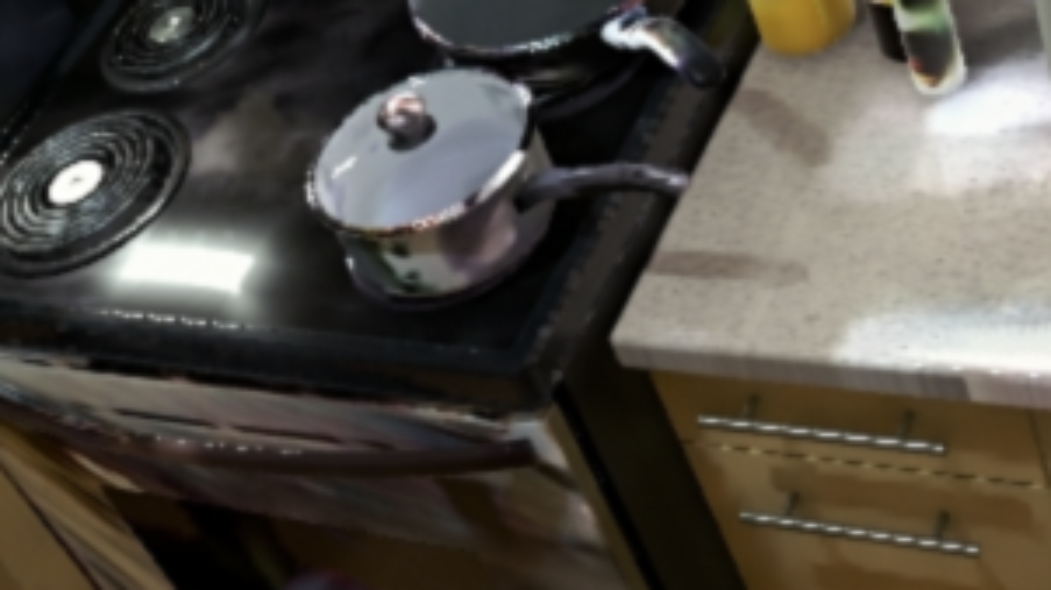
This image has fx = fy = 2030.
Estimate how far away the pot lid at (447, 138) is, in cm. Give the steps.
Real size ≈ 20.0 cm
Endpoints: (311, 207), (533, 96)
Apparent size = √((533 − 311)² + (207 − 96)²) = 248 px
Depth = focal length × real size ÷ apparent size = 2030 × 20.0 ÷ 248 = 163.7 cm
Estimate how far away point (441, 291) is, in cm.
163.5
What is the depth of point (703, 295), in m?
1.612
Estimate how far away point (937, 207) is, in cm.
156.7
